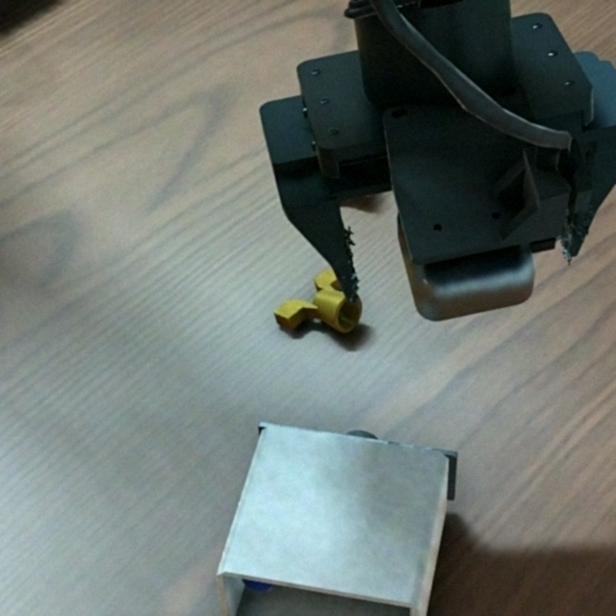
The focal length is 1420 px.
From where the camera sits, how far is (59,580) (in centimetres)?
61.8

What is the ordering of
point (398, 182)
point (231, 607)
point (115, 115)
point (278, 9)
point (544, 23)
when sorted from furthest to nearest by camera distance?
point (278, 9) > point (115, 115) > point (231, 607) > point (544, 23) > point (398, 182)

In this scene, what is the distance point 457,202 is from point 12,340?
318 millimetres

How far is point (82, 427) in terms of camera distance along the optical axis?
2.221ft

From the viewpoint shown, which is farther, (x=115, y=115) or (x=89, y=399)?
(x=115, y=115)

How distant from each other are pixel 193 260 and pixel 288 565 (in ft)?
0.772

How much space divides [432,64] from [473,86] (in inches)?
0.73

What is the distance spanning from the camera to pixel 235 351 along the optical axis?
2.321 ft

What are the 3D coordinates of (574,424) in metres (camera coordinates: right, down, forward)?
(0.125, 0.055, 0.667)

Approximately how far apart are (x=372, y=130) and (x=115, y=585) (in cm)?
23.7

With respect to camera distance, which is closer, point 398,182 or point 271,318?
point 398,182

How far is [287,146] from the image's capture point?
54.2 centimetres

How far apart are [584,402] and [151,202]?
0.267 m

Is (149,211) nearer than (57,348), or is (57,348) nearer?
(57,348)

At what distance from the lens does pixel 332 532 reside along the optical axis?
0.574 meters

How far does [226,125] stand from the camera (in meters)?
0.832

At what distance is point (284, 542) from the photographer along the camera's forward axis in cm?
57.1

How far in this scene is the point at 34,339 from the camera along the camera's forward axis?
71.9 cm

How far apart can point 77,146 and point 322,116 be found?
33.1cm

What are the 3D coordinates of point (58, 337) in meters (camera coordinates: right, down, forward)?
(-0.127, 0.015, 0.719)

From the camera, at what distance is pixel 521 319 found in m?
0.715

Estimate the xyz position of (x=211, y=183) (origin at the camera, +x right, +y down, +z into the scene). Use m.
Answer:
(-0.054, -0.070, 0.797)

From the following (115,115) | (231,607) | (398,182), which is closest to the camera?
(398,182)
